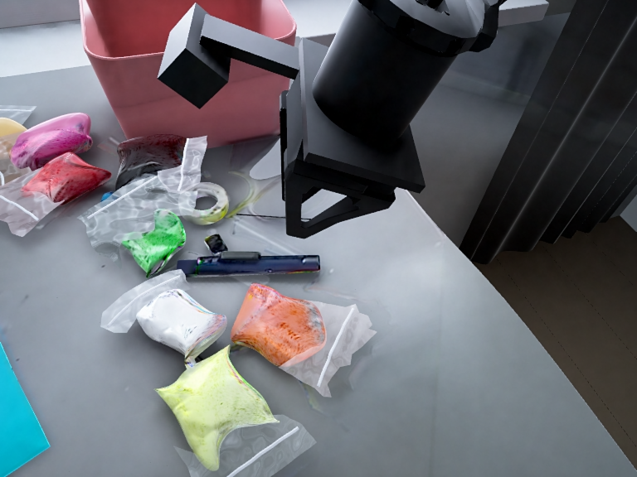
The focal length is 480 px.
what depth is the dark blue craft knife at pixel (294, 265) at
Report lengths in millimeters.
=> 369 millimetres
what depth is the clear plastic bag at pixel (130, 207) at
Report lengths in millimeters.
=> 388 millimetres
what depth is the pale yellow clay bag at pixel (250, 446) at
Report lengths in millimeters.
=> 281 millimetres
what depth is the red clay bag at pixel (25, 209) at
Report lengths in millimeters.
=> 384 millimetres
